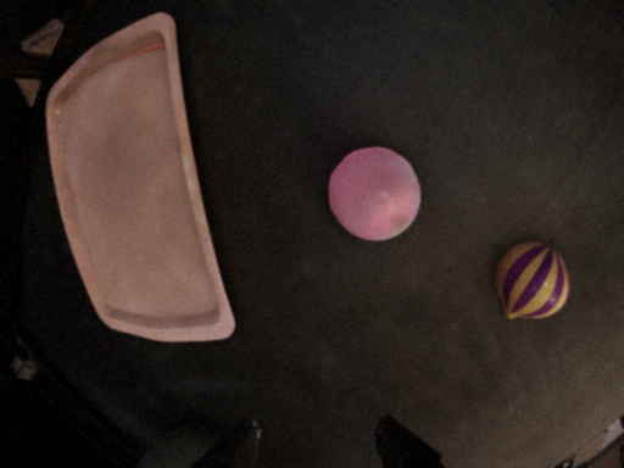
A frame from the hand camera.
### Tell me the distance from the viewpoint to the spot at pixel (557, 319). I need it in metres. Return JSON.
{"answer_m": 0.145}

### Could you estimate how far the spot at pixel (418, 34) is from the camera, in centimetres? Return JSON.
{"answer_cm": 11.5}

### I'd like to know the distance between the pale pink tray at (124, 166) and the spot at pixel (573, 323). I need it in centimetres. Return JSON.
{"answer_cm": 34.1}

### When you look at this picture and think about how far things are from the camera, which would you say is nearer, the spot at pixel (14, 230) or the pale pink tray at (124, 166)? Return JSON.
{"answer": "pale pink tray at (124, 166)"}

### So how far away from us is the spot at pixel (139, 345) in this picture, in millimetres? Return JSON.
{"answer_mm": 214}

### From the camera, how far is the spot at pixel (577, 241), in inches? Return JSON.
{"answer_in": 5.1}

